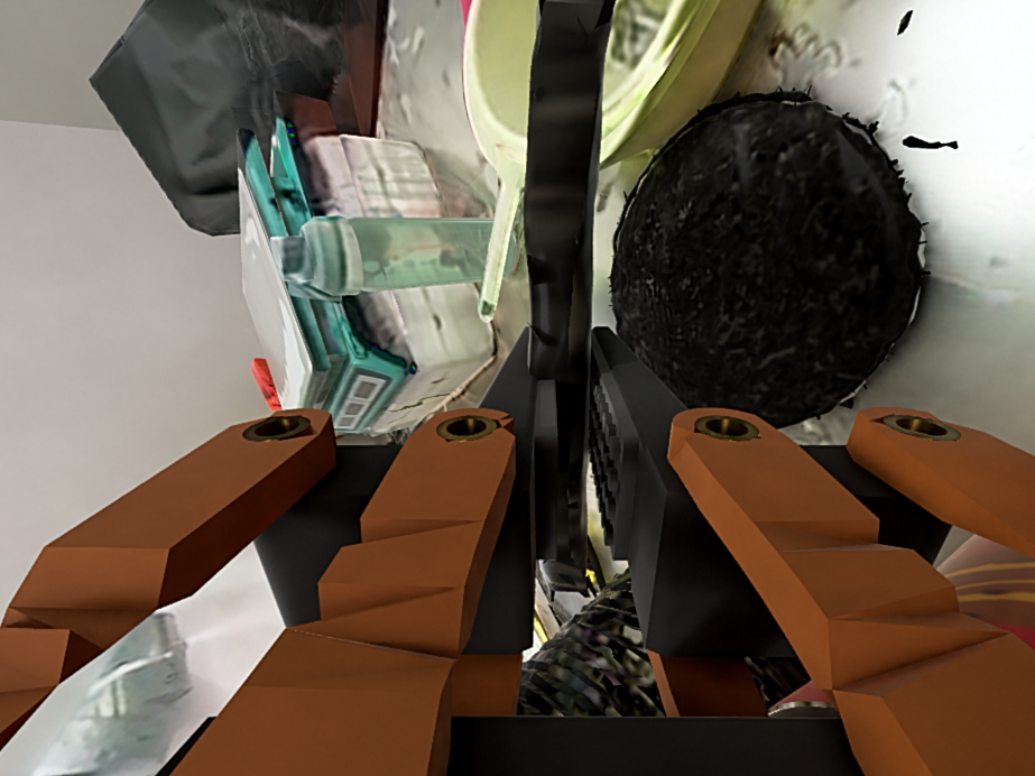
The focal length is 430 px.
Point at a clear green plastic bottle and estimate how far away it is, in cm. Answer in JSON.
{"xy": [417, 239], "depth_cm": 41.5}
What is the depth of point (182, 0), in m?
0.529
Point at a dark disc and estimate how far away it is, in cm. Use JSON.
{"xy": [572, 138], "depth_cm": 6.9}
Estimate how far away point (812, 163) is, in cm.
23.4
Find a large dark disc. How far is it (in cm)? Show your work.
Position in the image: (764, 230)
Opposite edges: (629, 206), (914, 314)
Span in pixels = √((914 - 629)² + (314 - 206)²) = 305 px
Physical span ≈ 20.0 cm
Distance from the camera = focal length · physical span / span in pixels = 430 · 20.0 / 305 = 28.2 cm
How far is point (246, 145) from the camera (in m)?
0.424
